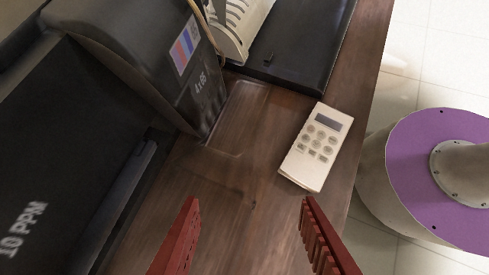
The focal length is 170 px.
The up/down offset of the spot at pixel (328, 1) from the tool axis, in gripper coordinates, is 19 cm up.
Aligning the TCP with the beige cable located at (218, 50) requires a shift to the left.
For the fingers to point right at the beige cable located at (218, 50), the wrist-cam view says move up.
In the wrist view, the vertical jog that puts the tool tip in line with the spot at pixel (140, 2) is 11 cm up.
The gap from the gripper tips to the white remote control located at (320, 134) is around 16 cm.
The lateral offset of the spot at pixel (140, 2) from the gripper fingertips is 7 cm to the left.
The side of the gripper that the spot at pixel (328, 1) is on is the right.
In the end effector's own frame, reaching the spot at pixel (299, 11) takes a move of 9 cm to the right, 17 cm up and 27 cm forward.
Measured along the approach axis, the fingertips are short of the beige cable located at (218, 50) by 11 cm.
